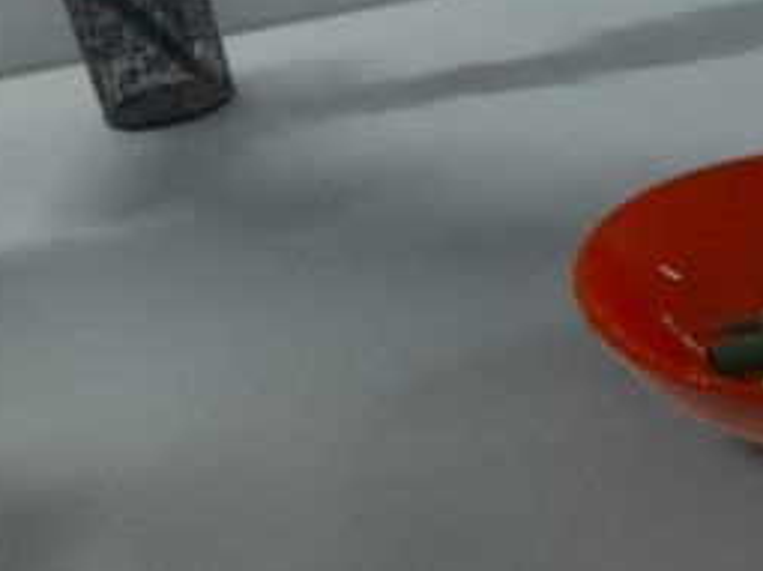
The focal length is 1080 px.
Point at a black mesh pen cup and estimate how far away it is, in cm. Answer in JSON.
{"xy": [207, 103], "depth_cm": 68.3}
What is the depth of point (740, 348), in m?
0.317
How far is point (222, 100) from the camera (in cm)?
67.5
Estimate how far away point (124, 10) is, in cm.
62.0
